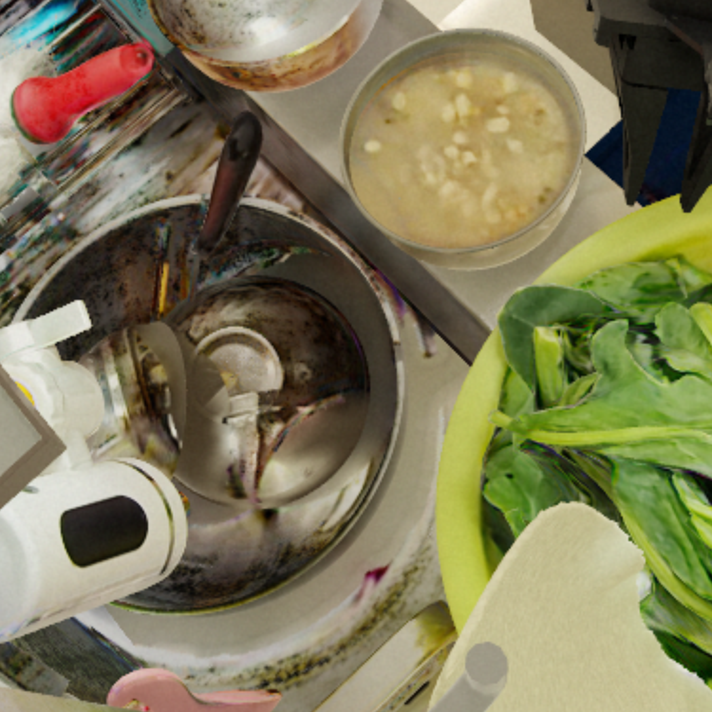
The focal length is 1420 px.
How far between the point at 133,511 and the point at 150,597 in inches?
15.83

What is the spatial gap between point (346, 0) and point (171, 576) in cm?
43.6

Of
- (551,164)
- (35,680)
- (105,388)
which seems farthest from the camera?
(105,388)

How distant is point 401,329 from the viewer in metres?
1.09

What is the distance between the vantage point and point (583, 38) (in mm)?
1587

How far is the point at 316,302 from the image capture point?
1044mm

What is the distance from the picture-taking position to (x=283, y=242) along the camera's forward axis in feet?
3.53

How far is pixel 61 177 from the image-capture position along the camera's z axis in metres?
1.19

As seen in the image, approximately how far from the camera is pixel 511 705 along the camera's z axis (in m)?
0.37

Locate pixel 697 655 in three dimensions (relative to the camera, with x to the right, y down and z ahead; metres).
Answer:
(0.168, 0.147, 0.717)

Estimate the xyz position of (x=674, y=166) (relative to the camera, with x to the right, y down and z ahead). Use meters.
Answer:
(0.211, -0.126, 0.939)

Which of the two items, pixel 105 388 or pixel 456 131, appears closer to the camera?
pixel 456 131

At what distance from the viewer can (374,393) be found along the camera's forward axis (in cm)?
105.9

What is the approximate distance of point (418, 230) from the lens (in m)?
0.83

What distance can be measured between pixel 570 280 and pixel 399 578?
35.0 centimetres

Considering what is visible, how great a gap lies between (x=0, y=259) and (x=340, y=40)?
430mm
